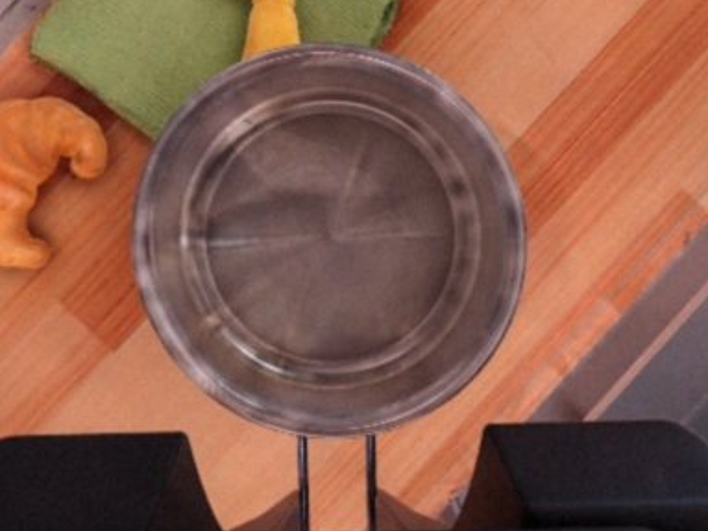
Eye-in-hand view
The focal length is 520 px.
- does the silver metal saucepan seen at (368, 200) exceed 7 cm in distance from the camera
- yes
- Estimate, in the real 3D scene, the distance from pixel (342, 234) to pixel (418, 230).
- around 2.3 cm
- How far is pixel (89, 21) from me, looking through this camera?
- around 18.2 cm
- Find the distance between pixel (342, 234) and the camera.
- around 15.9 cm
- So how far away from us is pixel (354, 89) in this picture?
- around 14.9 cm
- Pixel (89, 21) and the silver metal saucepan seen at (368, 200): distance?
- around 12.7 cm
